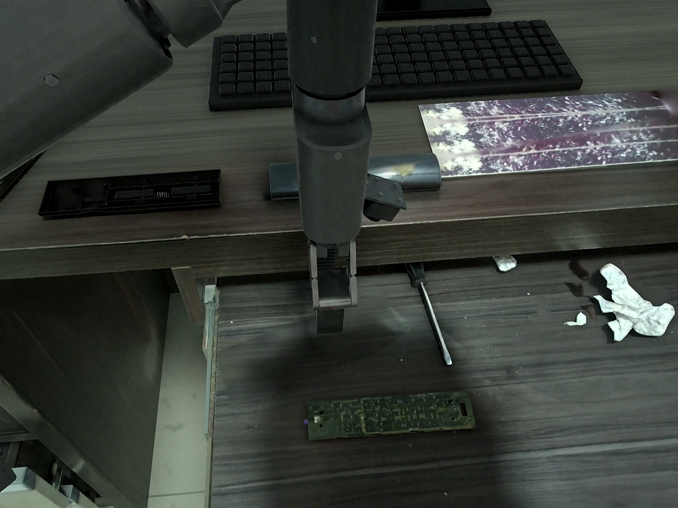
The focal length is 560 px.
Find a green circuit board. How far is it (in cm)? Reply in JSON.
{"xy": [416, 407], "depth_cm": 53.0}
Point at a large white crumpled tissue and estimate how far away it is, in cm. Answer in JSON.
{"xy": [647, 324], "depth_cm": 58.1}
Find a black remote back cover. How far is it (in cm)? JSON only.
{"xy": [98, 194], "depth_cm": 55.2}
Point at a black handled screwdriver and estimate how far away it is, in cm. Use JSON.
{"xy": [419, 276], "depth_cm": 61.4}
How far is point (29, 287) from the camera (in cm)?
76.0
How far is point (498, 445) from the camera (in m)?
0.515
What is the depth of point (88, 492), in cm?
108.8
